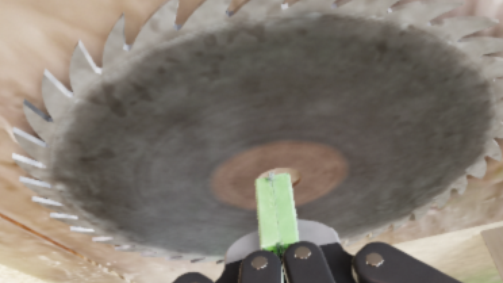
From the fingertips, the distance to the circular saw blade located at column 188, row 159 comes to 7 centimetres.
Projected onto the approach axis, the distance from the fingertips to the point at column 58, row 130 comes to 4 centimetres.
With respect to the gripper tips, the lateral displacement of the point at column 58, row 130 is 9 centimetres left.
The point at column 114, row 148 lies roughly 9 centimetres from the fingertips.
The straight-line distance between the gripper tips and the point at column 189, row 222 is 13 centimetres.
